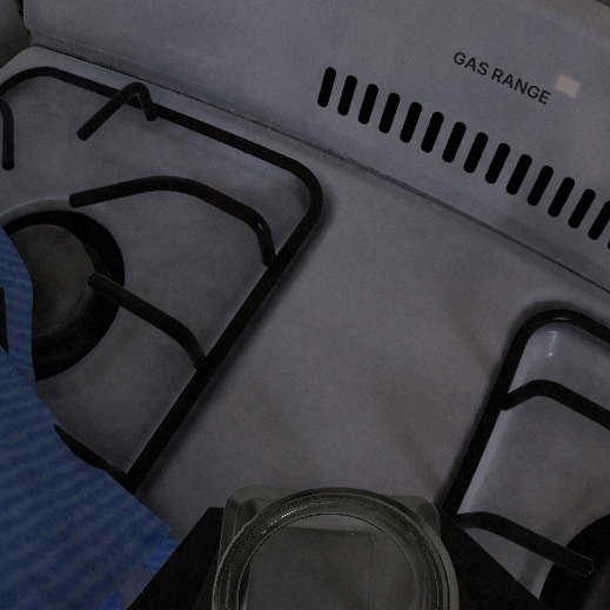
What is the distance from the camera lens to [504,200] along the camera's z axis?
0.239 metres

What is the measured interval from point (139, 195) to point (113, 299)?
105 mm

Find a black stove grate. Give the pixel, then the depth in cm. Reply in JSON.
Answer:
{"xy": [262, 287], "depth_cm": 23.7}

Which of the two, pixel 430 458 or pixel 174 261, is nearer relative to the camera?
pixel 430 458

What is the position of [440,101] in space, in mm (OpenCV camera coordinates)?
(60, -90, 227)

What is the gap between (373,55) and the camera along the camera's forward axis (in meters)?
0.229

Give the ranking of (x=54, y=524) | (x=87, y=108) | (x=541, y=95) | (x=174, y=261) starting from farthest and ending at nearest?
(x=87, y=108) → (x=174, y=261) → (x=541, y=95) → (x=54, y=524)

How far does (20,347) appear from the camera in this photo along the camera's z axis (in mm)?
204

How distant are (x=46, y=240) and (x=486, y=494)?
9.50 inches

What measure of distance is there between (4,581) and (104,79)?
287 mm

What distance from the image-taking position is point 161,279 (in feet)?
0.873

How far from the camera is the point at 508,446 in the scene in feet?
0.767

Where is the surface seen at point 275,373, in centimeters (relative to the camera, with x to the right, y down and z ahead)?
(-1.2, 2.7, 22.0)

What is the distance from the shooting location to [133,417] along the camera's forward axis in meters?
0.234

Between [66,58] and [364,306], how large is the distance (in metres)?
0.252

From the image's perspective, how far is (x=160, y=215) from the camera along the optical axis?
11.16 inches

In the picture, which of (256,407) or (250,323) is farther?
(250,323)

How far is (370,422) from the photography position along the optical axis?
0.213 m
